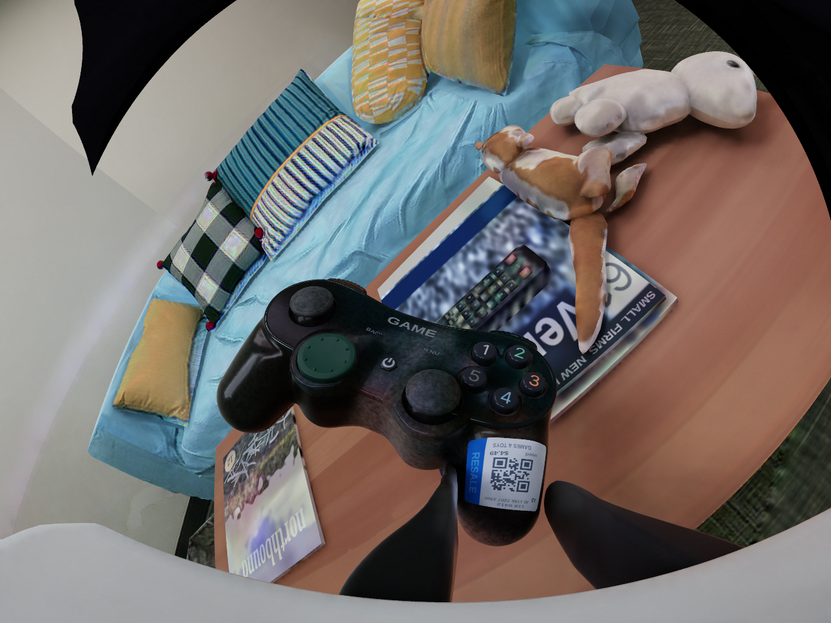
closest to fingertips between the white plush unicorn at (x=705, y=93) and the magazine at (x=593, y=379): the magazine
